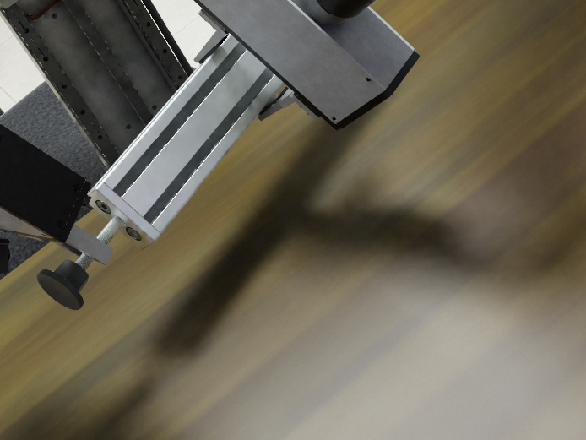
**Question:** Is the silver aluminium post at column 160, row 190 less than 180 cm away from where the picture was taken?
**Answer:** Yes.

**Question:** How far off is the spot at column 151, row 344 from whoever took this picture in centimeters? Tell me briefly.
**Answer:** The depth is 103.2 cm.

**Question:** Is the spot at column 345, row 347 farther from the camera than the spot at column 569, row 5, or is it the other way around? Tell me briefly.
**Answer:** The spot at column 569, row 5, I'd say.

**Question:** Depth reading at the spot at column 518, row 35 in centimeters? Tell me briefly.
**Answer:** It's about 112.3 cm away.

